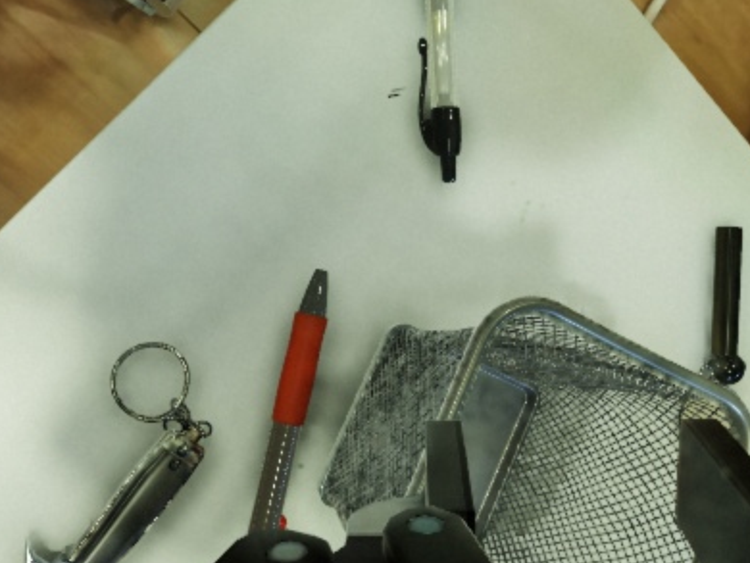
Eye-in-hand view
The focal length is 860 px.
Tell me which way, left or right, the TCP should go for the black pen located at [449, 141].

left

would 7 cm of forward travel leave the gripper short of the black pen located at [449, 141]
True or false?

true

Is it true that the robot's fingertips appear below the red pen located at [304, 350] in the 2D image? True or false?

true

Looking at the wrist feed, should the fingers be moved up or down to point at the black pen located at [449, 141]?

up

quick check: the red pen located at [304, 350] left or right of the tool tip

left

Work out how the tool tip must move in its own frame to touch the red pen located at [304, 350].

left by 6.7 cm; down by 1.9 cm; forward by 13.5 cm

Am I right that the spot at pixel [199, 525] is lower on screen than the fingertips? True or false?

true

